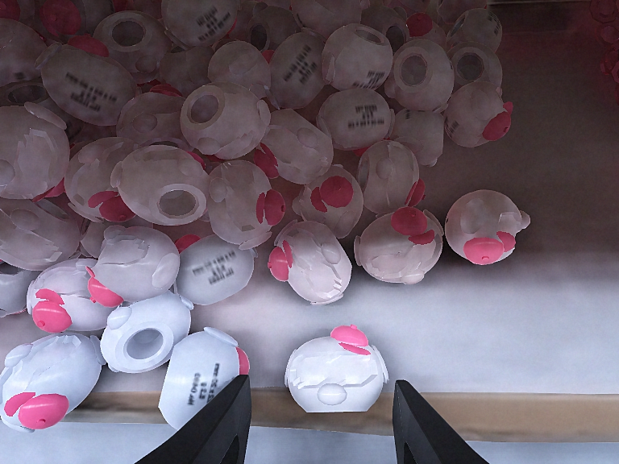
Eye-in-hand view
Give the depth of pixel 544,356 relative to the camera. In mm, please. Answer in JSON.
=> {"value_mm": 111}
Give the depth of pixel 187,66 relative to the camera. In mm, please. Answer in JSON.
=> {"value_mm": 123}
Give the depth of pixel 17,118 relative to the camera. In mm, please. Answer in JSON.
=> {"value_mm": 89}
